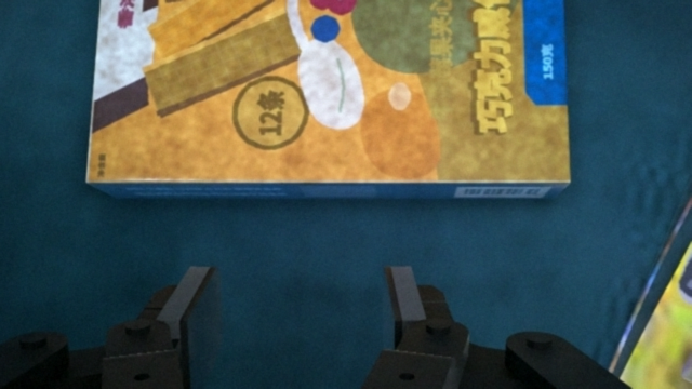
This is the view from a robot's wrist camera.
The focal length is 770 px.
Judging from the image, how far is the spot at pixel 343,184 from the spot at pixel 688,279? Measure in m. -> 0.115 m
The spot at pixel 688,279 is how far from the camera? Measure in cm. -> 24.9 cm
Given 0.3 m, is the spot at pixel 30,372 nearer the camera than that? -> yes
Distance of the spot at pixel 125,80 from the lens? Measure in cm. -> 25.2 cm
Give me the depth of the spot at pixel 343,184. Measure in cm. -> 24.1 cm
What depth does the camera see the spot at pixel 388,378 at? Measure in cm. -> 12.1 cm
